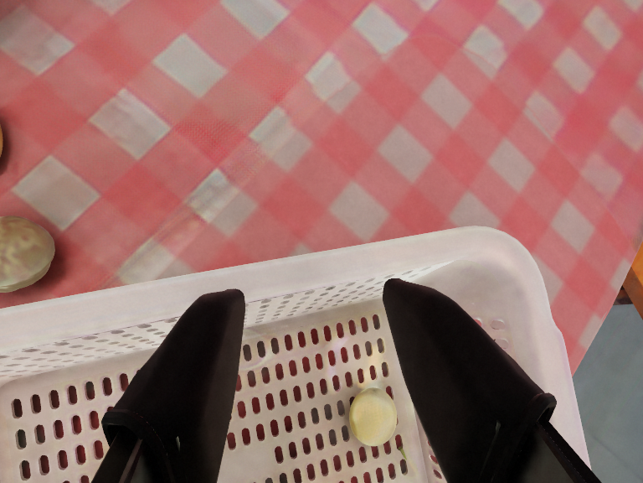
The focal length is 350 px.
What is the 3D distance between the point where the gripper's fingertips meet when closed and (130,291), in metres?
0.066

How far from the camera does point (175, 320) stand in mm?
140

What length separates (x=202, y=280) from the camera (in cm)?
12.6

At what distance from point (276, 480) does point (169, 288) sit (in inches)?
6.21

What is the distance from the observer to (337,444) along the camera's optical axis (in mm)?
224

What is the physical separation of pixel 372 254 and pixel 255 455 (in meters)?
0.151

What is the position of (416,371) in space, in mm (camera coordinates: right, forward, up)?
(21, 79, -29)

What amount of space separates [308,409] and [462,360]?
18.2 cm

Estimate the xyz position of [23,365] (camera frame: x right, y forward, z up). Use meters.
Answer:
(-0.130, 0.147, -0.054)

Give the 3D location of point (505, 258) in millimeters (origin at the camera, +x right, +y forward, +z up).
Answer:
(84, 165, -8)

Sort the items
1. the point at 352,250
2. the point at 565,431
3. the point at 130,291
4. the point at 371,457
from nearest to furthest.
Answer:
1. the point at 130,291
2. the point at 352,250
3. the point at 565,431
4. the point at 371,457

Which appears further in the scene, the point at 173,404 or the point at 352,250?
the point at 352,250

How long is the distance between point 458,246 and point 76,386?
0.693 feet

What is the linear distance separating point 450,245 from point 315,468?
164mm

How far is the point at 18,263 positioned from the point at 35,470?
110mm

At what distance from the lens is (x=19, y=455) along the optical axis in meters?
0.176

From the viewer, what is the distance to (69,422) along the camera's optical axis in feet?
0.603

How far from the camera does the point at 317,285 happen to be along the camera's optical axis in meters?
0.143

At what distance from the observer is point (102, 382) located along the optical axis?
0.191 m

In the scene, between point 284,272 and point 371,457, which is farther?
point 371,457

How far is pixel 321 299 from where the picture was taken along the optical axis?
184 mm

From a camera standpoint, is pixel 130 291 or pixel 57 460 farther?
pixel 57 460

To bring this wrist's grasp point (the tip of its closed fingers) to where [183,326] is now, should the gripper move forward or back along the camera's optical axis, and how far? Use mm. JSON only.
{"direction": "back", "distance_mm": 38}

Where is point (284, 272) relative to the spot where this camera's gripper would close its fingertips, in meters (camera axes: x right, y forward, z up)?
(-0.012, 0.031, 0.002)

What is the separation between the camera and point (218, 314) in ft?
0.235

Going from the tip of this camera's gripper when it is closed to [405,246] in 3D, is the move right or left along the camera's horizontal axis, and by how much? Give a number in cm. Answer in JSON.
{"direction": "right", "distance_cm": 3.8}

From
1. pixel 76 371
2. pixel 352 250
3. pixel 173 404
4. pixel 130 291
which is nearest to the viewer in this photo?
pixel 173 404
